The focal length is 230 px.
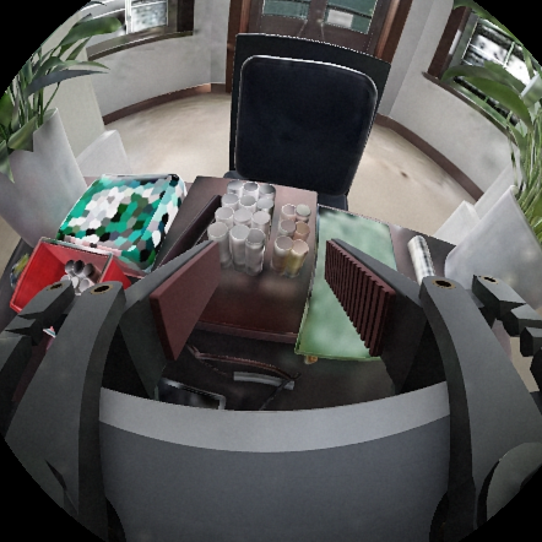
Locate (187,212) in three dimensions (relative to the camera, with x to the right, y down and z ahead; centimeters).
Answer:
(-9.2, -6.3, 22.9)

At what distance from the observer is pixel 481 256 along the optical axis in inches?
7.46

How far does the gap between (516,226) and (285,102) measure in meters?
0.543

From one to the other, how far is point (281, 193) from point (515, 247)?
0.283 meters

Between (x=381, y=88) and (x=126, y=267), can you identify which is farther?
(x=381, y=88)

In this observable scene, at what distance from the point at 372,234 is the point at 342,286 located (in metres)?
0.169

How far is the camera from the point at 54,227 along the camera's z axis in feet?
0.718

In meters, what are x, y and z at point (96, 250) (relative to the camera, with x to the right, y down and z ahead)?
(-0.171, -0.019, 0.174)

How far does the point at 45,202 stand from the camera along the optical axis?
0.612 feet

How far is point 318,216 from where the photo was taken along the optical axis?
0.232 meters

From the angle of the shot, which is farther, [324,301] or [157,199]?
[157,199]

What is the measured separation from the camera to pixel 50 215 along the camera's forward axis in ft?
0.667

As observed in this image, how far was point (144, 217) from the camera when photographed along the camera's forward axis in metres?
0.198

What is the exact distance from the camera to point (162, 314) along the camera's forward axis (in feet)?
0.176

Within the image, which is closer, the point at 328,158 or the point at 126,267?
the point at 126,267

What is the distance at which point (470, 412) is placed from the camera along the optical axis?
1.2 centimetres

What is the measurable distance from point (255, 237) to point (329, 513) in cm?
15.8
